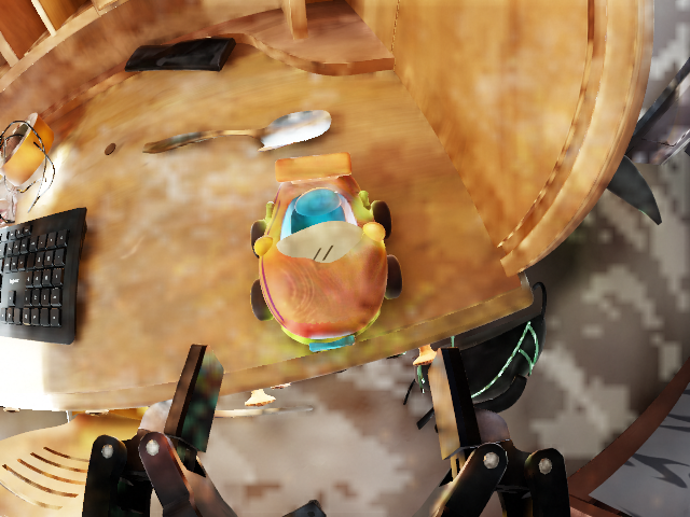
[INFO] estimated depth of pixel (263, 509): 0.69 meters.
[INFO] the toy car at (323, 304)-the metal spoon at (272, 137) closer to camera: The toy car.
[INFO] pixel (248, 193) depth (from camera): 0.24 meters.
